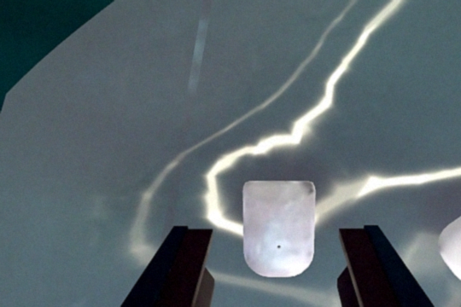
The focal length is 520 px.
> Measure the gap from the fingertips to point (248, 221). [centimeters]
1.4
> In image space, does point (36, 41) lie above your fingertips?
Yes.
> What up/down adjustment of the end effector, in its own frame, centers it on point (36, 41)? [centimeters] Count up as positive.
6.3
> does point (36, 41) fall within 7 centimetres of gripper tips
No.
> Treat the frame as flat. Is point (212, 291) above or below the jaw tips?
Below.
